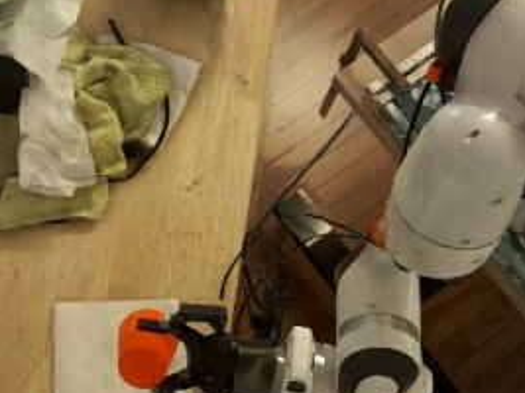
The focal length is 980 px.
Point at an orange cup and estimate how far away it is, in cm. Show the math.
Position in the image: (138, 370)
Opposite edges: (118, 348), (176, 348)
Size in pixels = 176 - 118 = 58 px
Physical size: about 7.2 cm
Depth = focal length * physical size / size in pixels = 980 * 7.2 / 58 = 121.7 cm
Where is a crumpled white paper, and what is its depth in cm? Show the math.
Position in the image: (58, 136)
Opposite edges: (19, 144), (84, 129)
Size in pixels = sqrt((84 - 19)^2 + (144 - 129)^2) = 67 px
Physical size: about 8.8 cm
Depth = focal length * physical size / size in pixels = 980 * 8.8 / 67 = 128.7 cm
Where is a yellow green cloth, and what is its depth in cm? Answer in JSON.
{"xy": [115, 120], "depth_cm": 133.8}
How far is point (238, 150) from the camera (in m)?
1.40
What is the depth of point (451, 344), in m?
2.29
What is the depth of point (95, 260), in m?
1.34
